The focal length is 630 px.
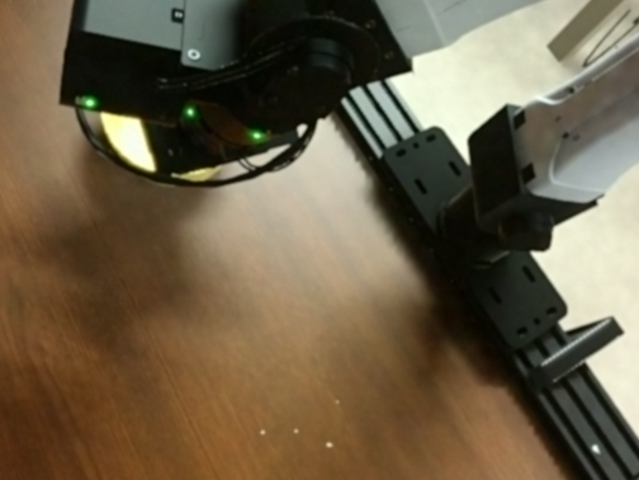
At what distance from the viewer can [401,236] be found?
0.576m

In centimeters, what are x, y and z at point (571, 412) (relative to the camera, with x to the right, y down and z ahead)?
(20.3, 13.8, 54.2)

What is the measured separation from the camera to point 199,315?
0.505 metres

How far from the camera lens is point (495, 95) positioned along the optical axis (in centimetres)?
162.3

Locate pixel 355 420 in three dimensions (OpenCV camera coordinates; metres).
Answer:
(0.026, 0.141, 0.511)

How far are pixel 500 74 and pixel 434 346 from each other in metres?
1.273

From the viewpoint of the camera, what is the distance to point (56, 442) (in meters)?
0.449

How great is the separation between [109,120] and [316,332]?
0.243 m

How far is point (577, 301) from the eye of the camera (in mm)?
1484

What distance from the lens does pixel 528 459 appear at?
21.22 inches

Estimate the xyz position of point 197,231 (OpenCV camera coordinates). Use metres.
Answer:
(-0.105, -0.008, 0.527)

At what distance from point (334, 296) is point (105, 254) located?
0.628 ft

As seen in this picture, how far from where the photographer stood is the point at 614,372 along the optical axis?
144.7 centimetres

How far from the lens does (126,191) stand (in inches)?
20.56

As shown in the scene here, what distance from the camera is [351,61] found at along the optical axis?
0.258 metres

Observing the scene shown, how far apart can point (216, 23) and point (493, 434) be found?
0.406 m
